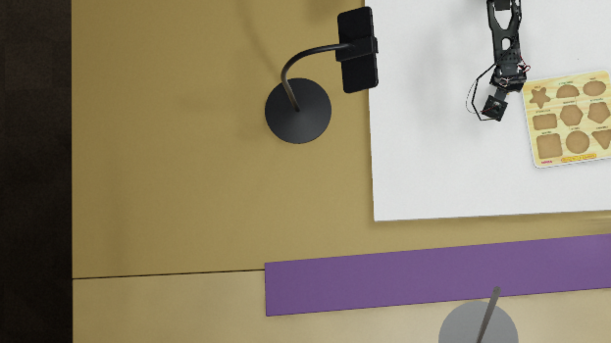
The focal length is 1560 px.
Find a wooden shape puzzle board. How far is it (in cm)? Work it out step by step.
Pixel: (579, 107)
Edges: (564, 74), (579, 162)
Span in pixels = √((579 − 564)² + (162 − 74)²) = 89 px
Real span ≈ 18.6 cm
Distance = focal length × real span / span in pixels = 1560 × 18.6 / 89 = 326.0 cm
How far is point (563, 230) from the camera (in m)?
3.187
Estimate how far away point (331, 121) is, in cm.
325.5
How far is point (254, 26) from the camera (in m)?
3.304
